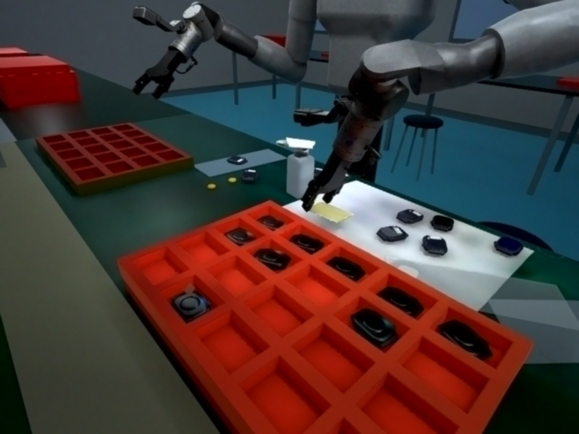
Report the depth value at the black smartwatch @ column 447, row 226.
About 69 centimeters from the camera.
depth of the translucent sheet @ column 253, row 157
Its depth is about 104 centimeters.
Please estimate how far the pale yellow card @ column 323, row 207 lies from the black smartwatch @ column 447, row 226.
Looks like 25 centimeters.
